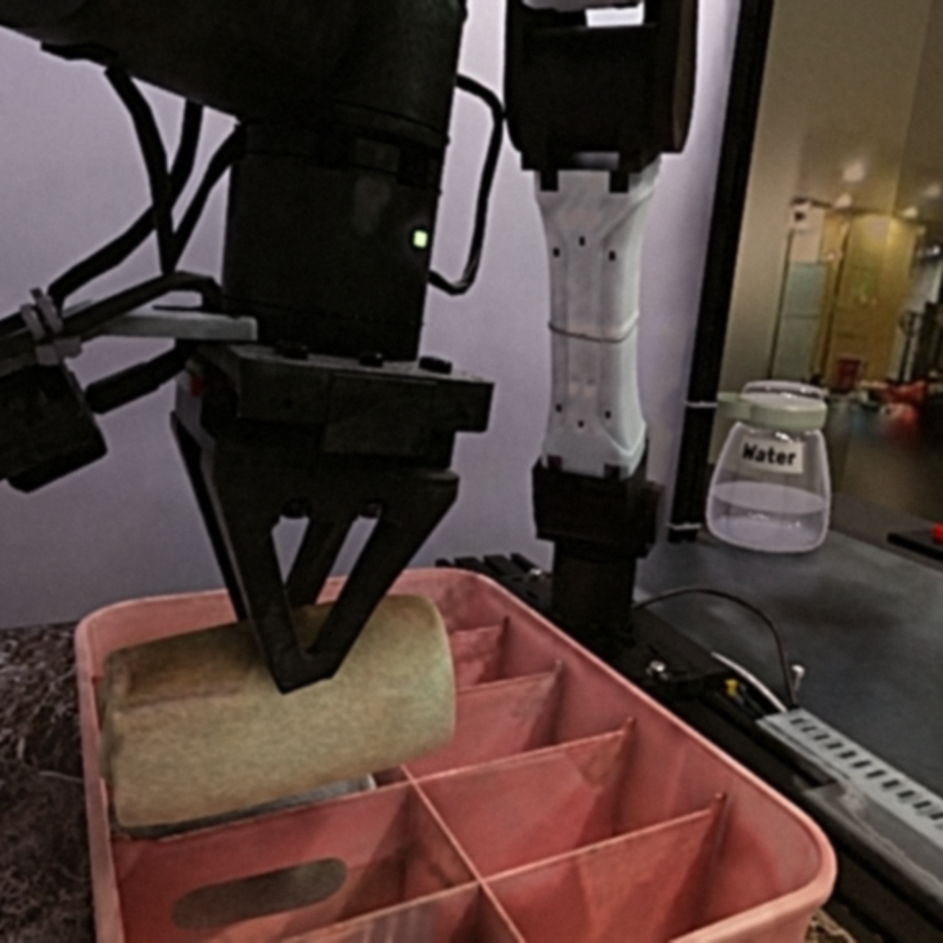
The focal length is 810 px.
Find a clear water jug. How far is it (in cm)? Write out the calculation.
Position in the image: (767, 493)
Edge pixels: (764, 549), (776, 430)
Apparent size = sqrt((776 - 764)^2 + (549 - 430)^2) = 120 px
True size ≈ 12.6 cm
Distance = focal length * true size / apparent size = 810 * 12.6 / 120 = 85.0 cm
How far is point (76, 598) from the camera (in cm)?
66.2
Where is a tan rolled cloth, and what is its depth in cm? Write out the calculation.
Position in the image: (221, 726)
Edge pixels: (98, 745), (453, 669)
Apparent size = sqrt((453 - 98)^2 + (745 - 669)^2) = 363 px
True size ≈ 10.4 cm
Distance = focal length * true size / apparent size = 810 * 10.4 / 363 = 23.2 cm
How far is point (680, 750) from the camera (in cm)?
35.1
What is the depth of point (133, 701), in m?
0.22
